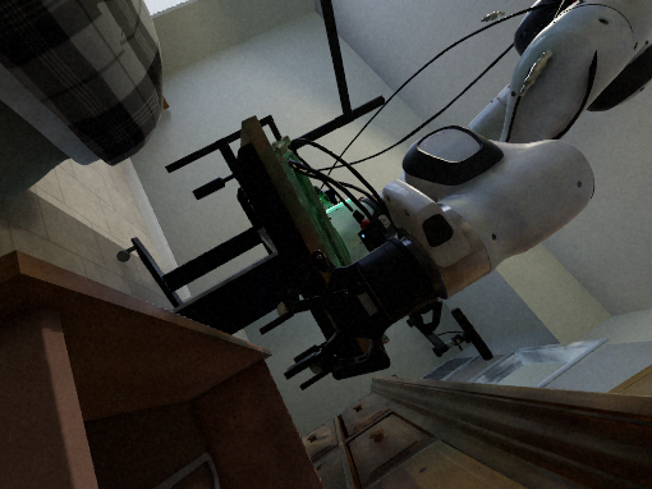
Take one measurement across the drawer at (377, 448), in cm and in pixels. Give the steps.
True span ≈ 15.8 cm
Endpoints: (355, 465), (411, 425)
Apparent span = sqrt((411 - 355)^2 + (465 - 425)^2) = 69 px
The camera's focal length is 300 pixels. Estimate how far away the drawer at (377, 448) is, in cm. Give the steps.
Distance from the camera = focal length * true span / apparent span = 300 * 15.8 / 69 = 68.7 cm
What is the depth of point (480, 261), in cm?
27.2
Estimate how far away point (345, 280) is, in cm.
31.1
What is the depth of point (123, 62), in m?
0.842
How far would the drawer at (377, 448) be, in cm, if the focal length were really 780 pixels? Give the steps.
Distance from the camera = focal length * true span / apparent span = 780 * 15.8 / 69 = 178.6 cm
